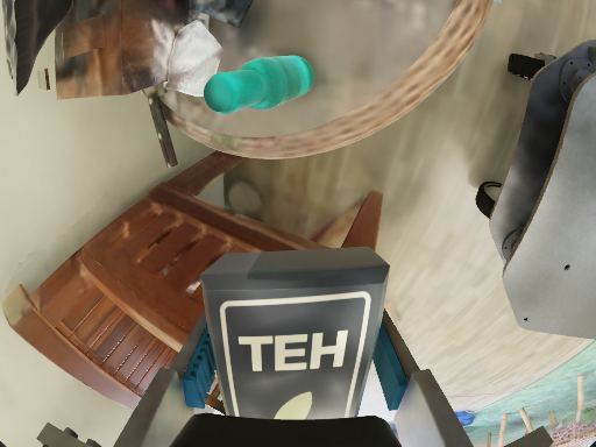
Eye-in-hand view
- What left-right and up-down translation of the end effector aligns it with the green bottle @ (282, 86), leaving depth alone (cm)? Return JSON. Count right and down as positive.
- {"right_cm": -1.1, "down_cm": -12.2}
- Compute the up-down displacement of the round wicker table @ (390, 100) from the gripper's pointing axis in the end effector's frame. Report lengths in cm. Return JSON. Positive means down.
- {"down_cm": -12.3}
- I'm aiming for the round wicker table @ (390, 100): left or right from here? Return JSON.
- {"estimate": "right"}
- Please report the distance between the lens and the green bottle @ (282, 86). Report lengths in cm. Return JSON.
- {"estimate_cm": 18.4}
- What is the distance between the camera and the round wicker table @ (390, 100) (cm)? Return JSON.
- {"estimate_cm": 22.2}
